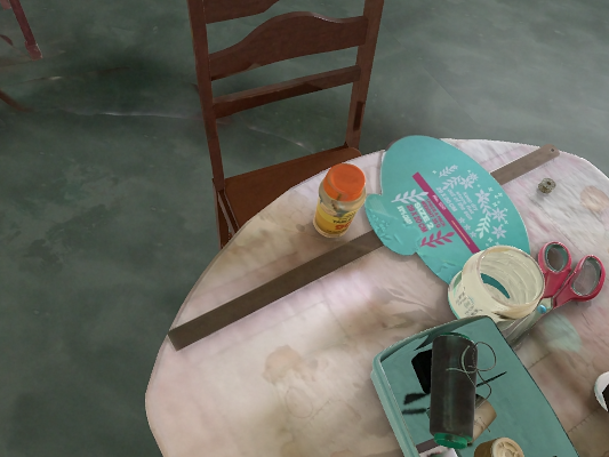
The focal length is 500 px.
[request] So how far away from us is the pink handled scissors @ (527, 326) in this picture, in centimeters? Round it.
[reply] 64
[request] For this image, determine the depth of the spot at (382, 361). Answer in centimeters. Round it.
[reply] 57
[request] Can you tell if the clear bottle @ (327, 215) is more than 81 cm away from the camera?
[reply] No.
